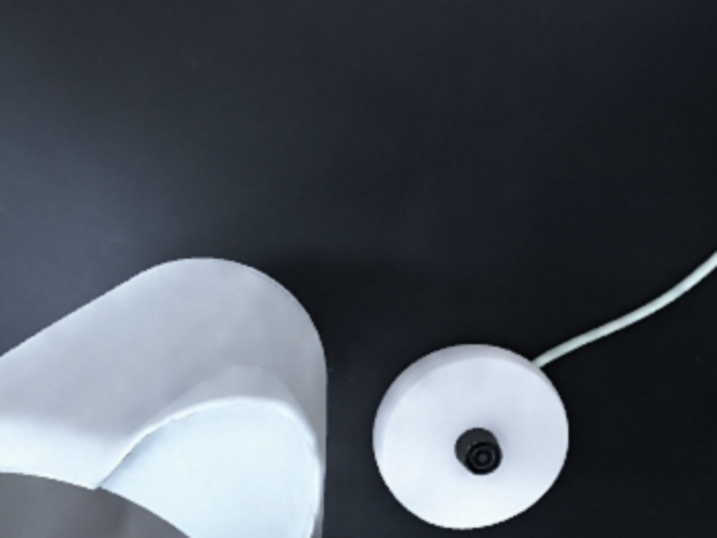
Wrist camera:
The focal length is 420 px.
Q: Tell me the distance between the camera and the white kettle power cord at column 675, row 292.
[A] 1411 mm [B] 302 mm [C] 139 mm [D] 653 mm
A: B
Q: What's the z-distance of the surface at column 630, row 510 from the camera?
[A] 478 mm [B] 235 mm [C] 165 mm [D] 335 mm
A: D
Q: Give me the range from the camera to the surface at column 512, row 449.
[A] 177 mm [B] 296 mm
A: B
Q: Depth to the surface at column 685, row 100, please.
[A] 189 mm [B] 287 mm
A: B
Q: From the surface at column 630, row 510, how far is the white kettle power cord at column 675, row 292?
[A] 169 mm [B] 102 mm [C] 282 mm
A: A
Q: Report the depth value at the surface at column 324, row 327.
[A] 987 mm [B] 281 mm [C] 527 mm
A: B
